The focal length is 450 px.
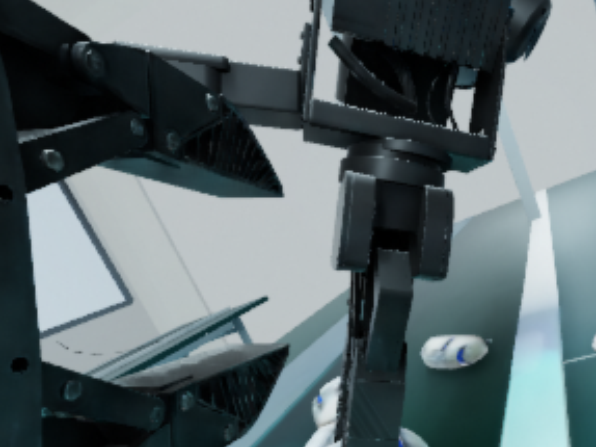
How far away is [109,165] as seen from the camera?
14.4 cm

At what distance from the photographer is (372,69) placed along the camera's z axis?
0.29 meters

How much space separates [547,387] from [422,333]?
0.33 meters

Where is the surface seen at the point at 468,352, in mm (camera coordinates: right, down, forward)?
(189, 141, 454)

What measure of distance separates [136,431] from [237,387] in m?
0.04

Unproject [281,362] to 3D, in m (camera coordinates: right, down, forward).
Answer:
(-0.004, 0.056, 0.181)

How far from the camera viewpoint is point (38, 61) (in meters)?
0.12

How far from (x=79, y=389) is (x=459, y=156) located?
19.0 cm

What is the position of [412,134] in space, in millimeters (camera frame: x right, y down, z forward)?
(59, -42, 223)

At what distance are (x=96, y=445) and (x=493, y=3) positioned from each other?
239 mm

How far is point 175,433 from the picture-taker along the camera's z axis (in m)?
0.12

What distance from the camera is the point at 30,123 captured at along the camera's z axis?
0.12m

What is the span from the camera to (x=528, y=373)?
1.250 feet

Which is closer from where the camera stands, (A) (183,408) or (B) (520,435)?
(A) (183,408)

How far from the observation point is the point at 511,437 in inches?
11.70

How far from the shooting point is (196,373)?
145 millimetres

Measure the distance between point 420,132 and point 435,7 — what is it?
5.9 cm

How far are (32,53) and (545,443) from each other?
1.081ft

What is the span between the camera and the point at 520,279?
70.7cm
